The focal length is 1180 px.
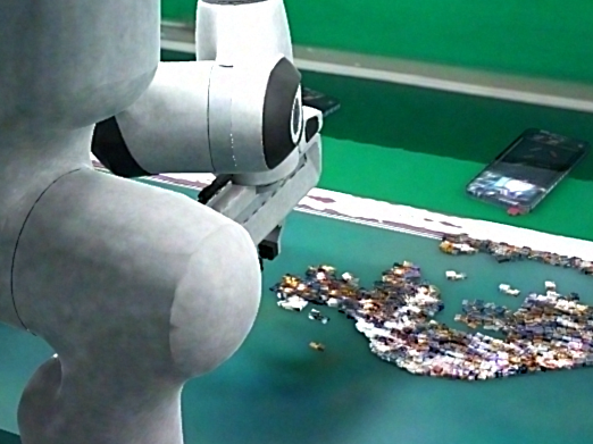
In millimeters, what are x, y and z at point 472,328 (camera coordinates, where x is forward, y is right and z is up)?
(1186, 172, -105)

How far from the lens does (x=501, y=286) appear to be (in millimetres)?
1236

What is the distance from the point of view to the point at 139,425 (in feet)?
2.433

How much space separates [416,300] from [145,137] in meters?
0.381

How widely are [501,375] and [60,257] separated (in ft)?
1.872

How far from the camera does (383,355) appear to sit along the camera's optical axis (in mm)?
1148

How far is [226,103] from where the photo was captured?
0.962m

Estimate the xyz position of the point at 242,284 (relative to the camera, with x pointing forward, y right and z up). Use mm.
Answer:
(669, -31, -35)

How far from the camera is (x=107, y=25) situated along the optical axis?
0.628m

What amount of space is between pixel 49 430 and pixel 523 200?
801mm

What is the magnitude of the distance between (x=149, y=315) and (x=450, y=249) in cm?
69.4

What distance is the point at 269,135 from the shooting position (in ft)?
3.175

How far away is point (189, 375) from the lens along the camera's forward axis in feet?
2.226

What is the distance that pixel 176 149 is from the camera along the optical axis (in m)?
0.975

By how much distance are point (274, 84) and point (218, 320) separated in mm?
357

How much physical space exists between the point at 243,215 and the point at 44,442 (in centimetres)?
40.5

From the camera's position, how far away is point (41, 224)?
67.9 cm

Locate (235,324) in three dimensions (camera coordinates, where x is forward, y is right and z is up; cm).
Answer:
(67.1, -3.5, -5.8)
